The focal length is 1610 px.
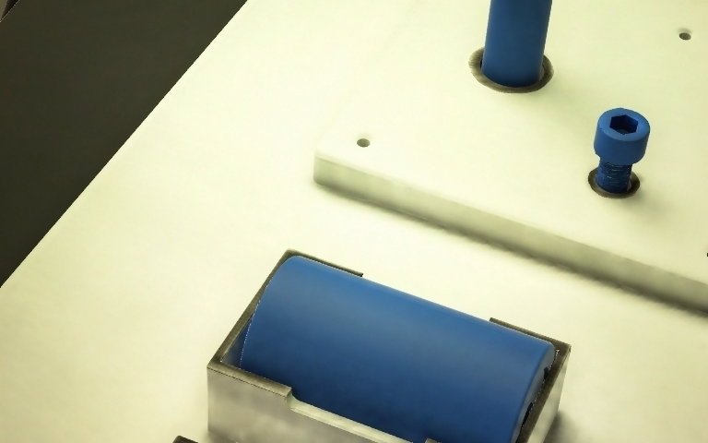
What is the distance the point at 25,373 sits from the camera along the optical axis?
1.155 feet

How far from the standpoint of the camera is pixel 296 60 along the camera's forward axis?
1.441 feet

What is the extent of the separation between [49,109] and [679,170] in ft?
0.544

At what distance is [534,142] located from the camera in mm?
405

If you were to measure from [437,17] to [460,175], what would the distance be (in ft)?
0.216

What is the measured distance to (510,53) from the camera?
0.415m

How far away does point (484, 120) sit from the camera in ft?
1.347

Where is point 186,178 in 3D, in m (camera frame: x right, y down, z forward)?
(-0.042, -0.011, 0.401)

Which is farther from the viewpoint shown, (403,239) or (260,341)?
(403,239)

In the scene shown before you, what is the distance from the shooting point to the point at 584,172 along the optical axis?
1.305 feet

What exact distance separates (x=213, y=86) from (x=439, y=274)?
0.089 meters

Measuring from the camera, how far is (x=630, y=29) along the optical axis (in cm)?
44.3

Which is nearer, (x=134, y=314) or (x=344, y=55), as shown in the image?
(x=134, y=314)

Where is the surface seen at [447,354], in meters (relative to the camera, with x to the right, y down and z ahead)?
(0.019, 0.026, 0.319)

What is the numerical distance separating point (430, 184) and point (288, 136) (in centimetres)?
4.5

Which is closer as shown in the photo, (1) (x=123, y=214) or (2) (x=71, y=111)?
(1) (x=123, y=214)

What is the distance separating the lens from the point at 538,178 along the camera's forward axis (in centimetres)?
39.5
